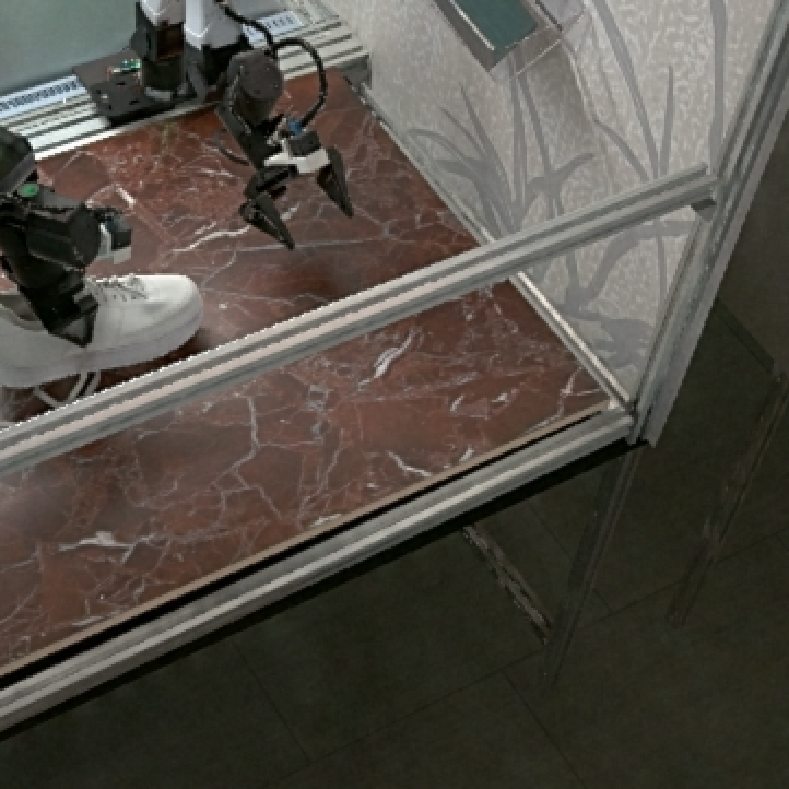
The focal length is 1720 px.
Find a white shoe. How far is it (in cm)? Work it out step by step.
Pixel: (169, 318)
Edge pixels: (142, 275), (146, 360)
Apparent span = √((146 − 142)² + (360 − 275)²) = 85 px
True span ≈ 10.4 cm
Distance from the camera = focal length × true span / apparent span = 1720 × 10.4 / 85 = 210.4 cm
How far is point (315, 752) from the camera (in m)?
2.730
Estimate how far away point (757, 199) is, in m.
2.293
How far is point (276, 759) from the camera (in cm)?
271.4
